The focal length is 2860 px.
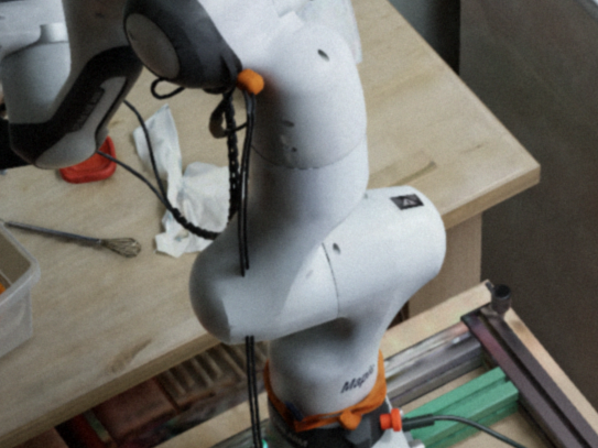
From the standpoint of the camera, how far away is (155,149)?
328.2 cm

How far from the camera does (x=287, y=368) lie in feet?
9.303

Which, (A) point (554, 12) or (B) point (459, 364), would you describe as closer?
(B) point (459, 364)

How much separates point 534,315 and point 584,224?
0.316m

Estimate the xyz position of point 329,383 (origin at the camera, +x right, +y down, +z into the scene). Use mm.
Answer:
(30, 158, 2828)

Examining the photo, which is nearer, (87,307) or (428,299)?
(87,307)

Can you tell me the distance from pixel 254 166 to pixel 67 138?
289 millimetres

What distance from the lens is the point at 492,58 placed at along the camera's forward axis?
3.767m

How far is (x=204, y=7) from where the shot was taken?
2508 millimetres

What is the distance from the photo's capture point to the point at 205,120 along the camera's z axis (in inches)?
131.28

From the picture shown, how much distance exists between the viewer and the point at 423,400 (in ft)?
10.273

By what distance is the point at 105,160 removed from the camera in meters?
3.291

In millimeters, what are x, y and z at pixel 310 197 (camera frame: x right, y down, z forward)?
(10, -24, 2620)

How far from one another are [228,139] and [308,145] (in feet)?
0.851

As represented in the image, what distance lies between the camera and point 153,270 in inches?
125.82

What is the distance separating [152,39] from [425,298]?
0.998m

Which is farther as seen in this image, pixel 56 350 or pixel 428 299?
pixel 428 299
